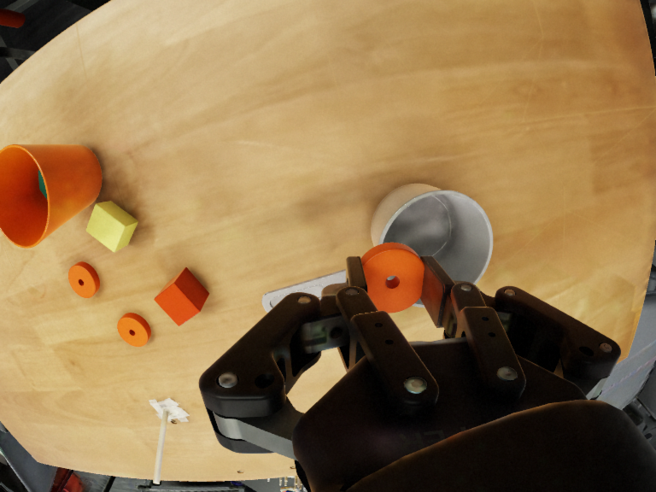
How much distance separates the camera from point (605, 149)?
25.1 centimetres

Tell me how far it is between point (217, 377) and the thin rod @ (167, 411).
34.3 centimetres

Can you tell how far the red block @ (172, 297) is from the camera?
24.7 centimetres

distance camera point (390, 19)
21.0 centimetres

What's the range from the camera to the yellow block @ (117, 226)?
22.8 centimetres

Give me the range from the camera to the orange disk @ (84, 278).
26.1 centimetres

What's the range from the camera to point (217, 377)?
7.9 centimetres

